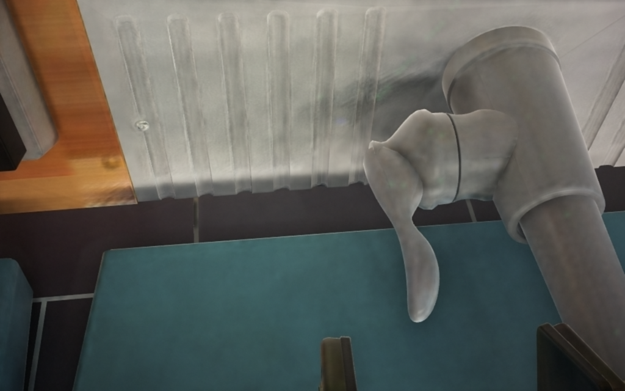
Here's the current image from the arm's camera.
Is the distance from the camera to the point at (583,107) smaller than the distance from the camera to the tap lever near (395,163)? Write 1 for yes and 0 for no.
0
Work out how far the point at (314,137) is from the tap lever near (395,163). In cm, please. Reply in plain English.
Straight-line distance, the point at (314,137) to the tap lever near (395,163): 7.2 centimetres.
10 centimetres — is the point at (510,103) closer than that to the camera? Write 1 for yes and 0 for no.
0
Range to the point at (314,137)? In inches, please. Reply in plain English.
The point at (314,137) is at a depth of 11.8 inches.
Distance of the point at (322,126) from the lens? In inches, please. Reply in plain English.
In this image, the depth of the point at (322,126) is roughly 11.6 inches.
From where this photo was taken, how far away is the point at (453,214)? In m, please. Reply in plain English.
The camera sees the point at (453,214) at a depth of 0.319 metres.
